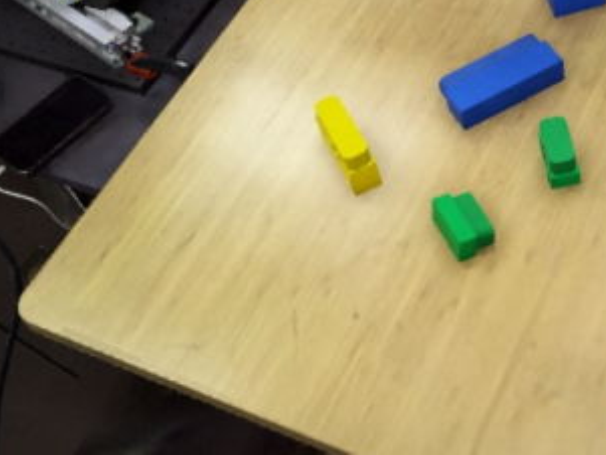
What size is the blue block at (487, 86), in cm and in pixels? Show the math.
Physical size ≈ 13.2 cm
Edges: (448, 106), (556, 52)
Size in pixels = √((556 − 448)² + (106 − 52)²) = 121 px
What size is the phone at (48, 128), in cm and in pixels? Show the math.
Physical size ≈ 14.8 cm
Edges: (4, 166), (98, 86)
Size in pixels = √((98 − 4)² + (166 − 86)²) = 123 px
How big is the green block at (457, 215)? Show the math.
Physical size ≈ 6.6 cm
Edges: (444, 194), (479, 249)
Size in pixels = √((479 − 444)² + (249 − 194)²) = 65 px
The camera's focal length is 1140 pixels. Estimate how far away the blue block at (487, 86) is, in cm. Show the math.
Depth = focal length × physical size ÷ size in pixels = 1140 × 13.2 ÷ 121 = 124.4 cm
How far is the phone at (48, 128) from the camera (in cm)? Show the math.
Depth = focal length × physical size ÷ size in pixels = 1140 × 14.8 ÷ 123 = 137.2 cm
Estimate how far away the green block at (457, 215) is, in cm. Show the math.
Depth = focal length × physical size ÷ size in pixels = 1140 × 6.6 ÷ 65 = 115.8 cm
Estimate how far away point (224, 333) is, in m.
1.11
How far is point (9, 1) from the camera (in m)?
1.54
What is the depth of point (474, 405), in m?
1.02
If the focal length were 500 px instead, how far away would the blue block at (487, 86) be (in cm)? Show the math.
Depth = focal length × physical size ÷ size in pixels = 500 × 13.2 ÷ 121 = 54.5 cm
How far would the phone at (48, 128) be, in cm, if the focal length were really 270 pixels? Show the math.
Depth = focal length × physical size ÷ size in pixels = 270 × 14.8 ÷ 123 = 32.5 cm
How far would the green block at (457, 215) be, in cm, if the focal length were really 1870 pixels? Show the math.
Depth = focal length × physical size ÷ size in pixels = 1870 × 6.6 ÷ 65 = 189.9 cm
